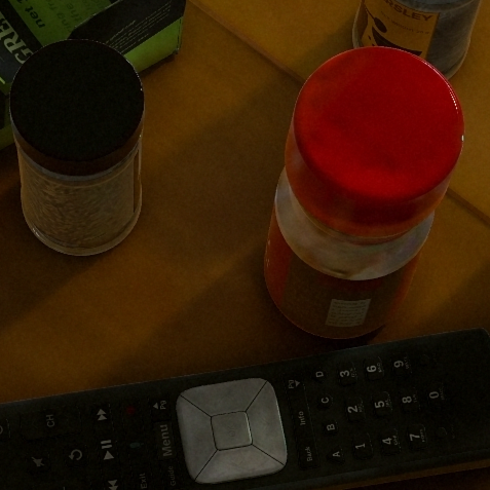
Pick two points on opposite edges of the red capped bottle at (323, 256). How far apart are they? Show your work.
Actual span ≈ 5.2 cm
Edge pixels: (267, 240), (410, 283)
Span in pixels = √((410 - 267)² + (283 - 240)²) = 149 px
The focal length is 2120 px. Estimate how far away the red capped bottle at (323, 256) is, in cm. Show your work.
Depth = focal length × actual span / span in pixels = 2120 × 5.2 / 149 = 74.0 cm
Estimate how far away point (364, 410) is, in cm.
72.6
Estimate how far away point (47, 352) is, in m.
0.76
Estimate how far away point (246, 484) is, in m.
0.72
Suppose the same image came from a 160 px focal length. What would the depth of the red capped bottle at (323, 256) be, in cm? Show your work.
Depth = focal length × actual span / span in pixels = 160 × 5.2 / 149 = 5.6 cm
